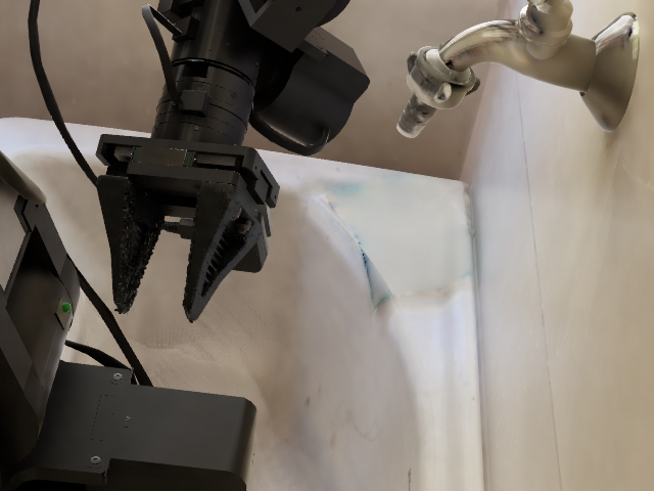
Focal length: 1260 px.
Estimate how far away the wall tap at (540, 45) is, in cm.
56.6
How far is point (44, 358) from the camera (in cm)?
42.0
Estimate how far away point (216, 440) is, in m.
0.452
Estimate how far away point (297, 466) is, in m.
1.023
